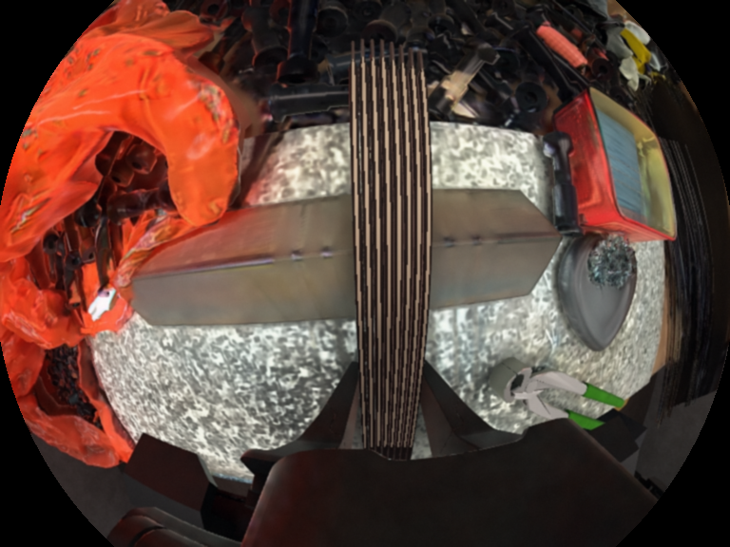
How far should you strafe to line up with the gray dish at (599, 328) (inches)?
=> Right 7in.
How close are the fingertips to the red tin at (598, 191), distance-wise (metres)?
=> 0.17m.
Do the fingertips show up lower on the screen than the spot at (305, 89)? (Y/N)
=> Y.
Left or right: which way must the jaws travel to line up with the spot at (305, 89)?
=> Left.
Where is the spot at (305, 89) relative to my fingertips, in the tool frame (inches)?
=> Left 2in / up 6in / forward 2in.
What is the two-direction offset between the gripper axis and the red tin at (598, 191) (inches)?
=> Right 5in / up 4in.
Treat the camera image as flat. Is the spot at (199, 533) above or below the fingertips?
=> Below.
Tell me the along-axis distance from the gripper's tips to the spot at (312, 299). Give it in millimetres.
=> 12mm.
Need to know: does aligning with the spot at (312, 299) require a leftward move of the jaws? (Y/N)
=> Y.
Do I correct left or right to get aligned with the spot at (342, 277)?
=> Left.
